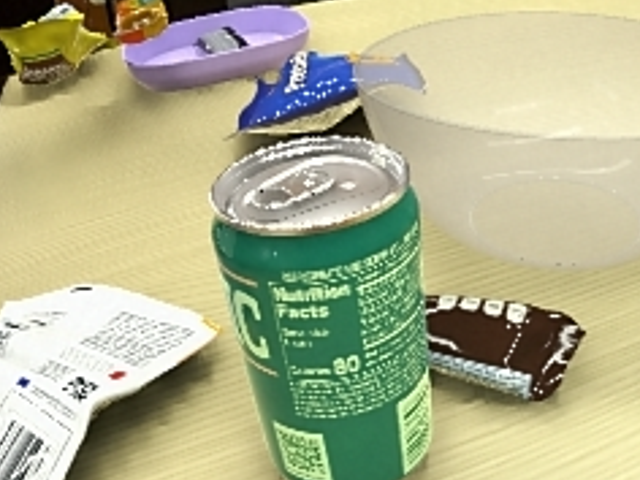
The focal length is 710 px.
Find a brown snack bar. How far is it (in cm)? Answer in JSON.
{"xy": [475, 340], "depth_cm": 26.0}
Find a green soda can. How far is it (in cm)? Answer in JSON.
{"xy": [337, 408], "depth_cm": 19.7}
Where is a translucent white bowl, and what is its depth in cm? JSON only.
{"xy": [489, 109], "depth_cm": 41.4}
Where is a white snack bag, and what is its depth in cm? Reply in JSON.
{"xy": [4, 435], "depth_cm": 21.3}
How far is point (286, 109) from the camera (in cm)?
42.5
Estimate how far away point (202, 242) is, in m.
0.37
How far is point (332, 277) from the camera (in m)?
0.17
